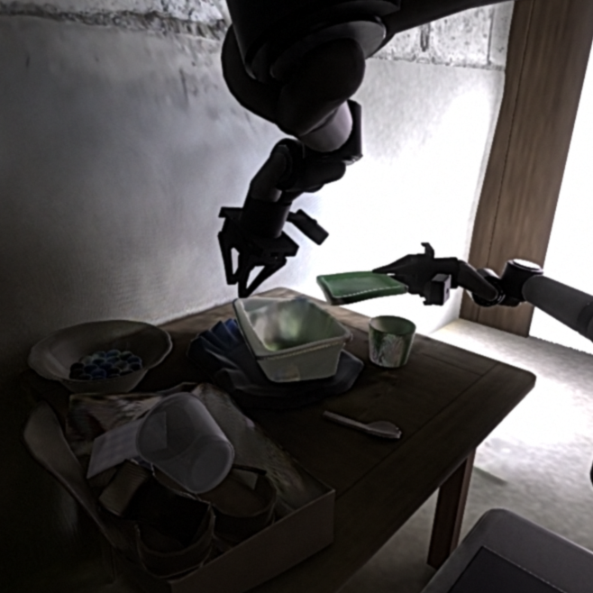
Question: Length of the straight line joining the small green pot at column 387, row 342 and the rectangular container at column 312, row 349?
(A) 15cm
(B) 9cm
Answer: (A)

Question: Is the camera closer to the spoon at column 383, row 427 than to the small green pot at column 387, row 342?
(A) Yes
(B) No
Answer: (A)

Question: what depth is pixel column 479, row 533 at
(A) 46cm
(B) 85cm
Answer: (B)

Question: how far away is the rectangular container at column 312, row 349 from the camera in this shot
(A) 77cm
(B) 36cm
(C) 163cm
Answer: (A)

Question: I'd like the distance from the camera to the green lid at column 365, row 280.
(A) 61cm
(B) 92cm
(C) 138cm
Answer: (B)

